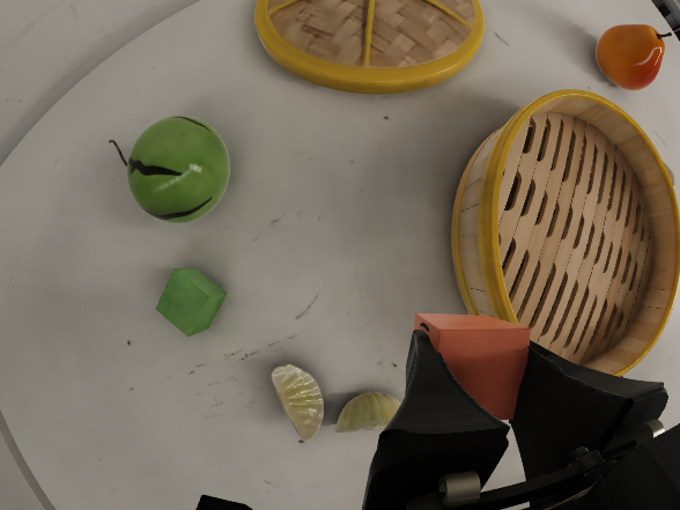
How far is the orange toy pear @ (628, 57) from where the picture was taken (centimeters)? 16.9cm
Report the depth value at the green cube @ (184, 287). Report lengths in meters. 0.193m
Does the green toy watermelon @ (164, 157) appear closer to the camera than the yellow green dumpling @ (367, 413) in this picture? yes
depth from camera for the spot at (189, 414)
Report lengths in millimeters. 224mm
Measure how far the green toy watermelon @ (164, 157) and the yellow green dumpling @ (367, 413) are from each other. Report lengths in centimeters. 21.1cm
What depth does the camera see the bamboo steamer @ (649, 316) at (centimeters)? 16.8cm
